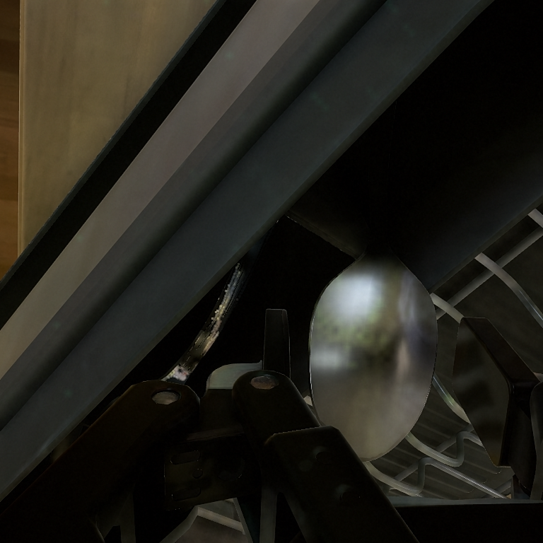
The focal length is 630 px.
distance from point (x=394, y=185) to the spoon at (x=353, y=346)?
Roughly 5.8cm

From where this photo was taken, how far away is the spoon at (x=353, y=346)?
Roughly 15.6cm

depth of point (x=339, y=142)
Roughly 13.3cm

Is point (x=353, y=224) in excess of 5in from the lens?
Yes

